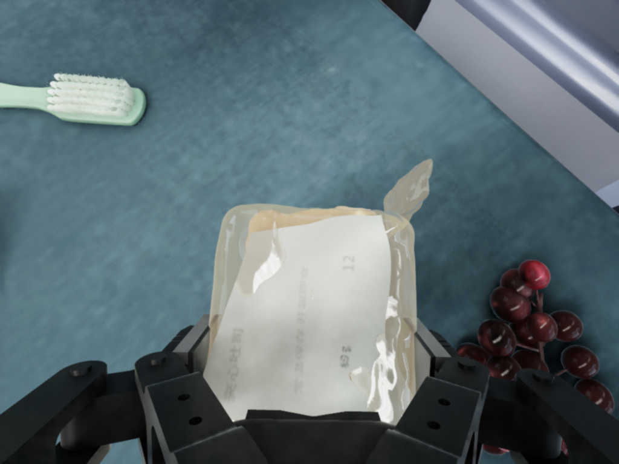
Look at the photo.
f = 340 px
Q: I'm trying to tell which is farther from the camera, the spot at (532, 6) or the light green brush at (78, 99).
A. the light green brush at (78, 99) B. the spot at (532, 6)
A: B
Q: Judging by depth only, is the dark red grapes at (517, 287) nearer to the viewer than the spot at (416, 114)?
A. Yes B. No
A: A
Q: How far from the camera would you say the spot at (334, 346) is?
A. 2.6 inches B. 1.4 inches C. 4.7 inches
A: C
Q: depth of the spot at (589, 22)
A. 11.9 inches B. 5.6 inches C. 2.7 inches
A: A
Q: From the camera's point of view, which is nearer: the spot at (483, 281) or the spot at (612, 38)?
A. the spot at (612, 38) B. the spot at (483, 281)
A: B
Q: Estimate how far from the lens the spot at (497, 153) is.
A. 4.8 inches B. 10.1 inches
A: B
